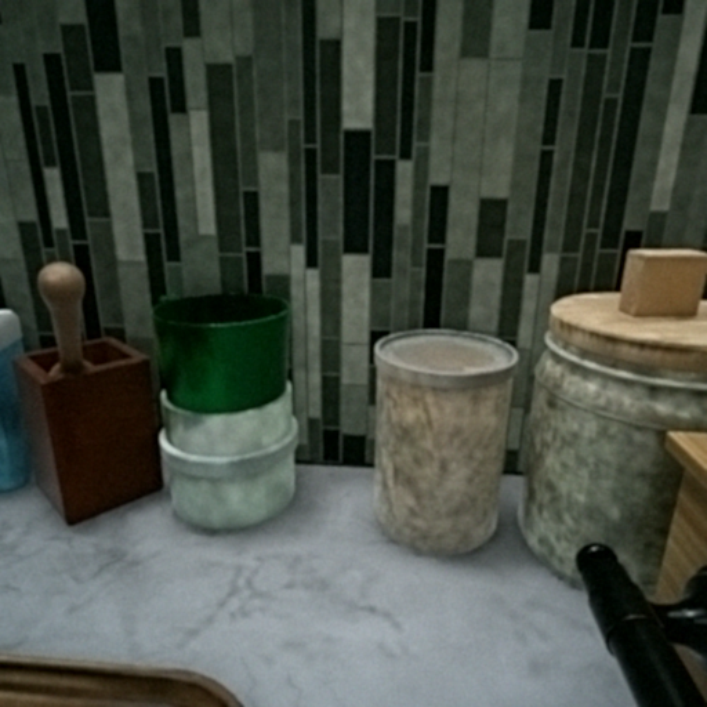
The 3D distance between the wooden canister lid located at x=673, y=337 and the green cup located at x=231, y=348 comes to 282 mm.
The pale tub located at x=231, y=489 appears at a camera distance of 416 mm.
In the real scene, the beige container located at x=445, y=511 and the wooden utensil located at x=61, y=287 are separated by 293 mm, point to point.
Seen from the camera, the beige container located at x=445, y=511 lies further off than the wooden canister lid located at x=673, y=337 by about 75 mm.
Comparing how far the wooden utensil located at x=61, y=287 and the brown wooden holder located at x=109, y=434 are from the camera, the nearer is the wooden utensil.
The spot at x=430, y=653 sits 319 mm from the camera.
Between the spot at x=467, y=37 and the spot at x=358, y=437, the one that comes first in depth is the spot at x=467, y=37.
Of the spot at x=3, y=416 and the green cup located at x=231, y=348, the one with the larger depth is the spot at x=3, y=416.
